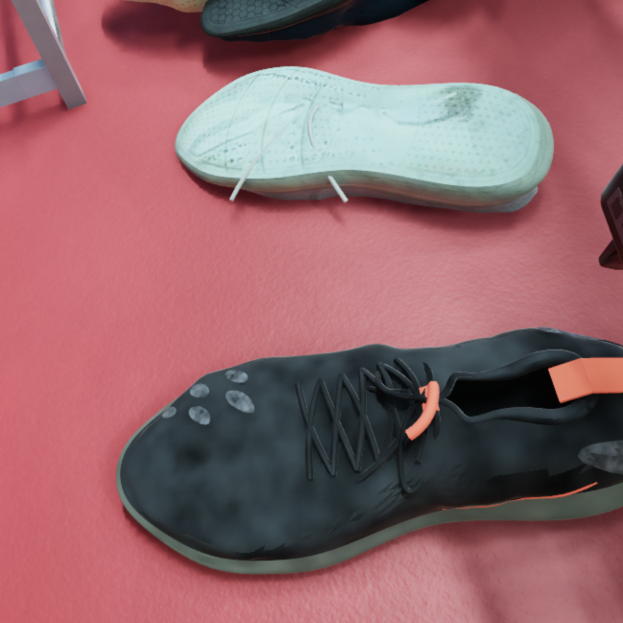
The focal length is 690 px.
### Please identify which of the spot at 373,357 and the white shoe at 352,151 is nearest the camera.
The spot at 373,357

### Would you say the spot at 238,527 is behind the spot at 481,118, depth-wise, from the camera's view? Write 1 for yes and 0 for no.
0

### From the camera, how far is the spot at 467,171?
About 42.6 cm

